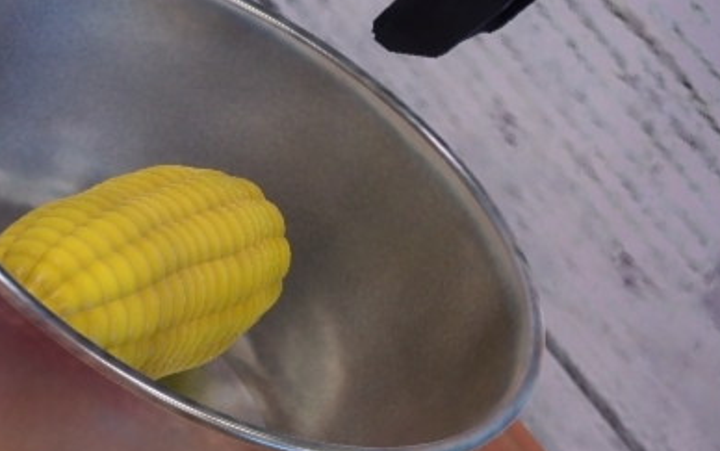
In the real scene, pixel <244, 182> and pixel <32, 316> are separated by 93 millimeters, point to point.
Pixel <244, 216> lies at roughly 617 millimeters from the camera.
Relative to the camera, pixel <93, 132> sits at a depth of 651 millimeters.
